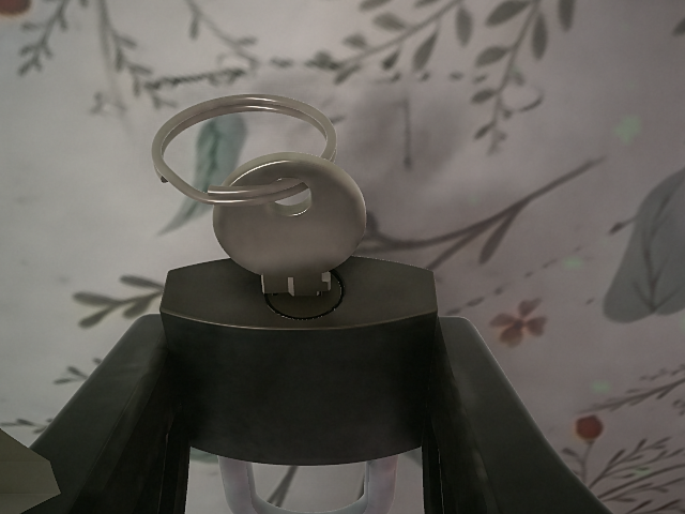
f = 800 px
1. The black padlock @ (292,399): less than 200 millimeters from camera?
yes
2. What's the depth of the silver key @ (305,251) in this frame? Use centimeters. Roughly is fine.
9
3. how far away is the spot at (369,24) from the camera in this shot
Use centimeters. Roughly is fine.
11
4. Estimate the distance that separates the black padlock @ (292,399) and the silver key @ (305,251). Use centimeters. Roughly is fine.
2
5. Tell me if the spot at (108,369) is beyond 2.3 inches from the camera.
yes
